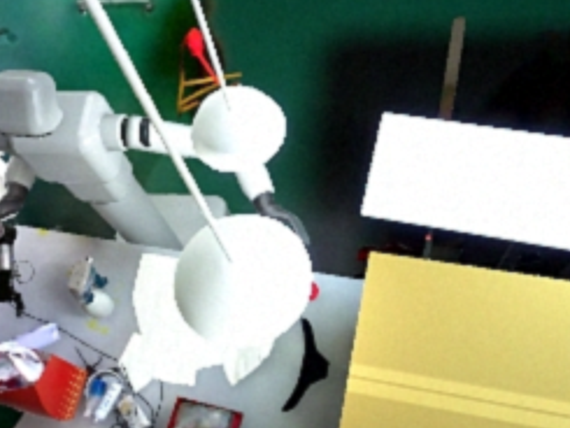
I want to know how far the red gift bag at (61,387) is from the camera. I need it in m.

1.75

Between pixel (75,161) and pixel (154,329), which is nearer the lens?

pixel (75,161)

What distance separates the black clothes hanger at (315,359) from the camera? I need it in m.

1.82

